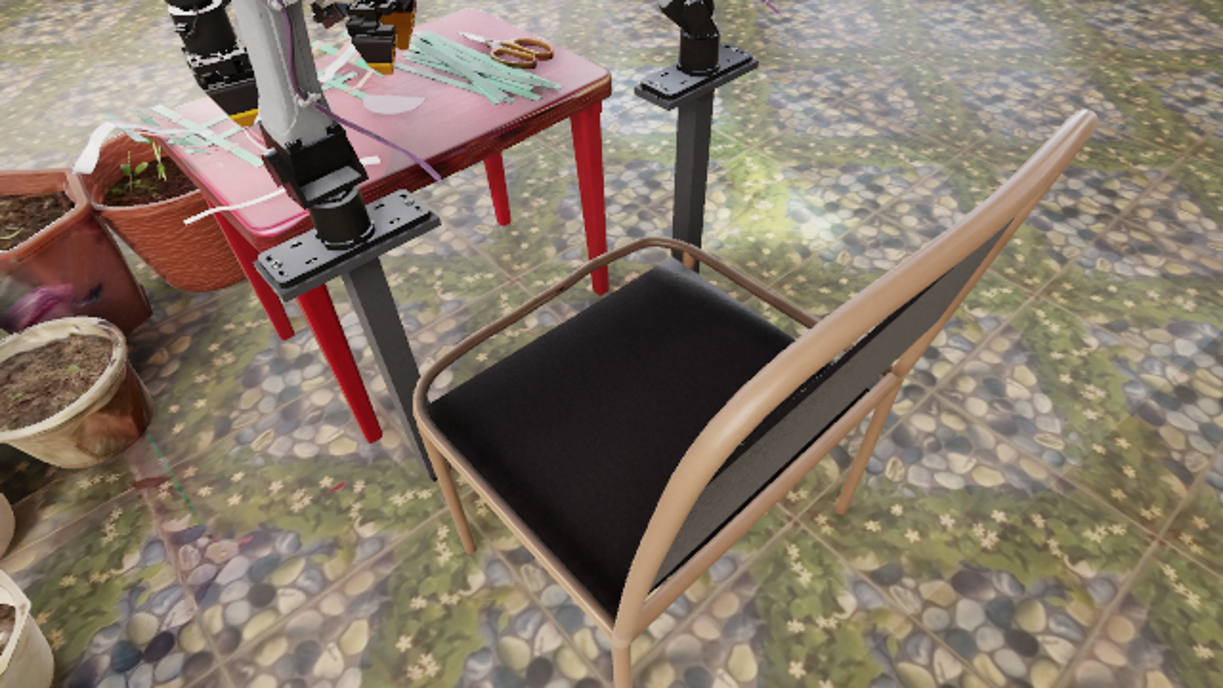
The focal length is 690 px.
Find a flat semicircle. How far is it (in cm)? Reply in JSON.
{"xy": [394, 102], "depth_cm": 110.7}
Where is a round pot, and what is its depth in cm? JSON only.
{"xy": [92, 417], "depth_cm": 117.0}
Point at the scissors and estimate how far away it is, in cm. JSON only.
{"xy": [514, 44], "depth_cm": 121.8}
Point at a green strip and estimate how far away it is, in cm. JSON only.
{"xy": [459, 67], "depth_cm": 116.9}
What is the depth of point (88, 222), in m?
1.319
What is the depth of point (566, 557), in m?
0.769
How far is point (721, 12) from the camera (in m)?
2.552
